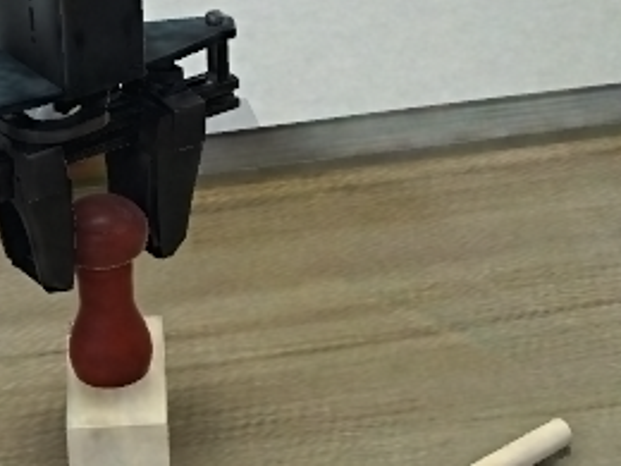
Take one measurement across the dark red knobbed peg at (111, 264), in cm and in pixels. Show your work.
True size ~ 6.0 cm
Endpoints: (111, 193), (111, 388)
Apparent size = 388 - 193 = 195 px
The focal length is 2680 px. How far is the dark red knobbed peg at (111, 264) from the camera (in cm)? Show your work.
Distance = focal length * true size / apparent size = 2680 * 6.0 / 195 = 82.5 cm
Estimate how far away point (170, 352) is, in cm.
87.1
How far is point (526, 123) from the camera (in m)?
1.002
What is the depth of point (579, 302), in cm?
88.4
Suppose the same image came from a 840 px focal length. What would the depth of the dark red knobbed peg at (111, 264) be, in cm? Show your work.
Distance = focal length * true size / apparent size = 840 * 6.0 / 195 = 25.8 cm
